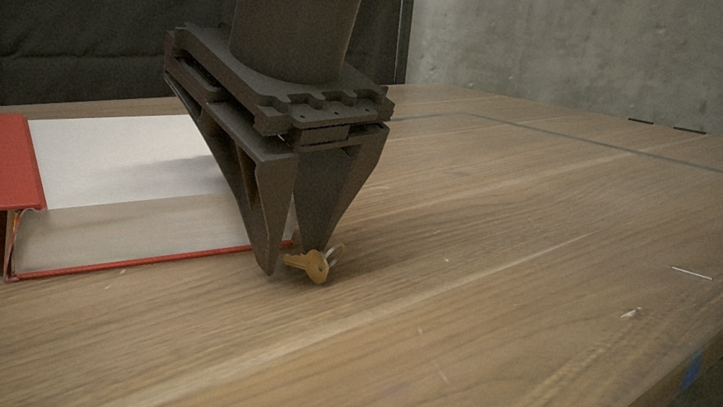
Please tell me the depth of the surface at (275, 161) as seen from the camera.
(A) 18.2 inches
(B) 54.5 inches
(C) 10.5 inches
(D) 31.5 inches
=> (C)
Which of the two, the surface at (210, 68) or the surface at (643, 56), is further from the camera?
(A) the surface at (210, 68)
(B) the surface at (643, 56)
=> (B)
How far is the surface at (114, 328) located from the key seen at (315, 259)?
(A) 1.4 inches
(B) 2.4 inches
(C) 0.8 inches
(D) 4.1 inches
=> (D)
